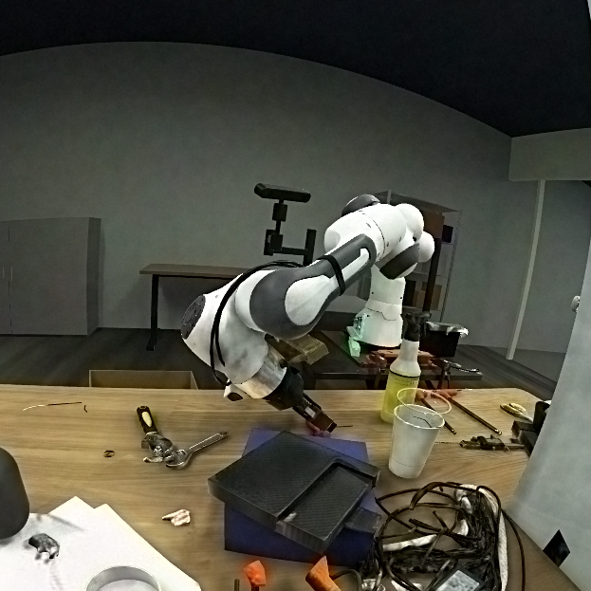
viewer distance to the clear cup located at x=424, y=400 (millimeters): 596
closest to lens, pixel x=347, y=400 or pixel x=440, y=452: pixel x=440, y=452
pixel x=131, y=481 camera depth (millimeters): 459
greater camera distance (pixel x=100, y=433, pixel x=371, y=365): pixel x=371, y=365
